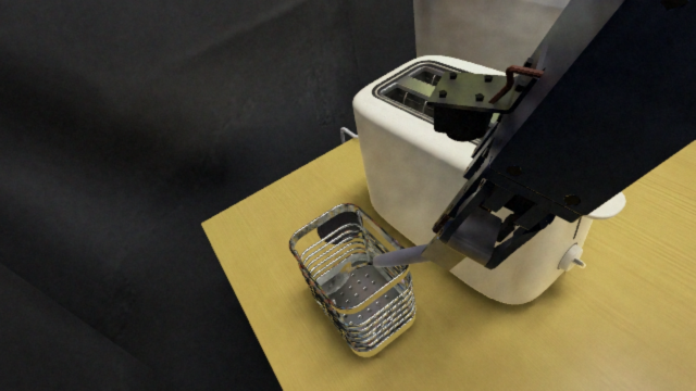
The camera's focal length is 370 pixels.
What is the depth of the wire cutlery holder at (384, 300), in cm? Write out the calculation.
Physical size ≈ 13.3 cm
Edges: (318, 217), (402, 332)
Size in the image = √((402 - 318)² + (332 - 217)²) = 142 px
Distance from the camera = focal length × physical size / size in the image = 370 × 13.3 / 142 = 34.7 cm
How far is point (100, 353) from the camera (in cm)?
53.4
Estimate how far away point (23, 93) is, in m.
0.386
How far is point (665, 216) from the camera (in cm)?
40.1
